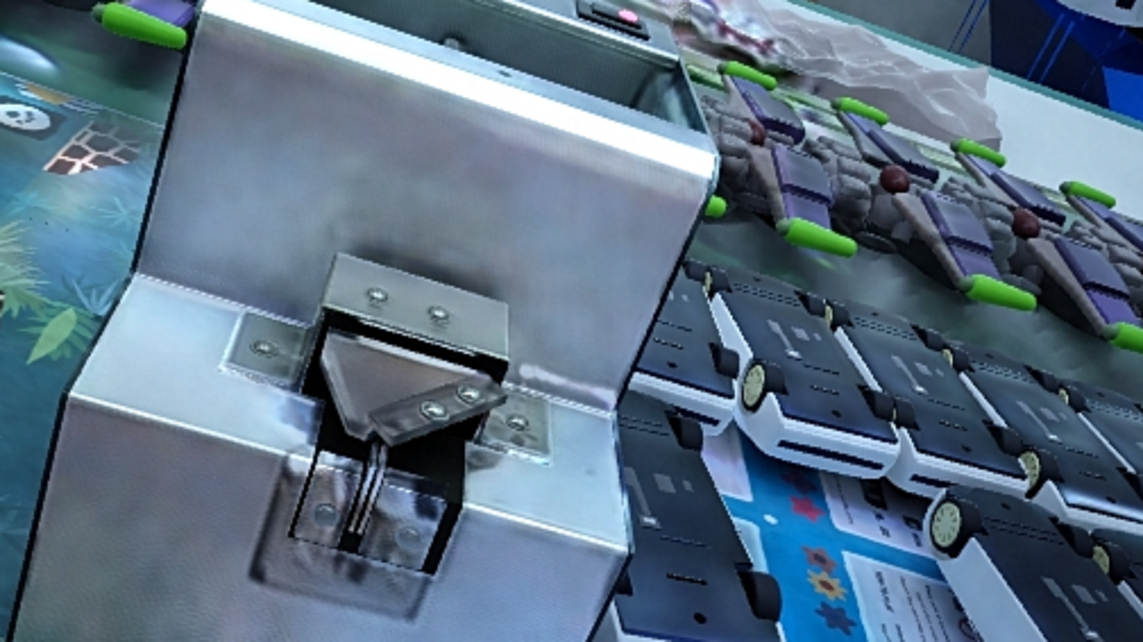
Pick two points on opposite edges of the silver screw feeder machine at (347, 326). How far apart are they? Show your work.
Actual size ~ 12.2 cm
Opposite edges: (129, 274), (625, 394)
Apparent size = sqrt((625 - 129)**2 + (394 - 274)**2) = 510 px
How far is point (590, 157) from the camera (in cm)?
29.6
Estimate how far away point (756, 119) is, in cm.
81.1
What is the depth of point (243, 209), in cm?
30.0
